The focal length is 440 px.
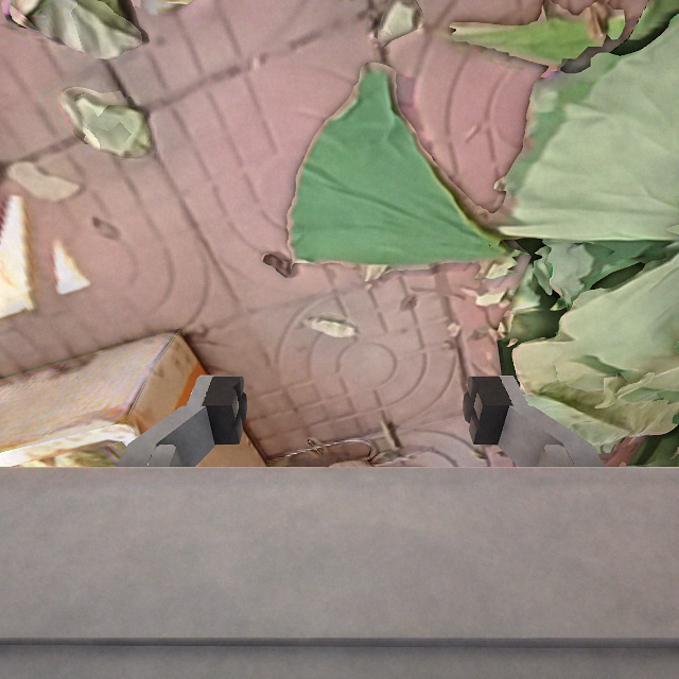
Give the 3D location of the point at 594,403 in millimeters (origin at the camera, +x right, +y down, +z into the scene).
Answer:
(405, 102, 705)

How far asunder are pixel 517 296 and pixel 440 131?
26.8cm

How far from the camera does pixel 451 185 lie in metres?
0.580

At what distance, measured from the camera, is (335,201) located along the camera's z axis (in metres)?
0.595

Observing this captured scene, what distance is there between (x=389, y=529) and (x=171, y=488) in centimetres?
5.0

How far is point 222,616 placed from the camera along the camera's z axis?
0.262 feet

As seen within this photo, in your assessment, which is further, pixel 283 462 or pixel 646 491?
pixel 283 462

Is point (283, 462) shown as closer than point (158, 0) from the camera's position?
No

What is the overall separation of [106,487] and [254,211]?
0.551 m

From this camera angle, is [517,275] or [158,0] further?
[517,275]

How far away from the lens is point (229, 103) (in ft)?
1.756

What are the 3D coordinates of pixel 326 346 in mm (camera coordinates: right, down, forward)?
(-22, 11, 730)

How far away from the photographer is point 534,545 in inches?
3.57

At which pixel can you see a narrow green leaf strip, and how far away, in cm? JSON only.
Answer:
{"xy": [546, 34], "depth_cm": 48.4}

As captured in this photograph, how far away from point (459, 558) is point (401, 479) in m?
0.021

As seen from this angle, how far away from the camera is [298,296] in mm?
679

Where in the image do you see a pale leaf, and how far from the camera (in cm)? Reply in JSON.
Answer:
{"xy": [607, 186], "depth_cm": 52.0}

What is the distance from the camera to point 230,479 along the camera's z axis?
104 mm

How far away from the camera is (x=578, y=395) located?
0.700 metres
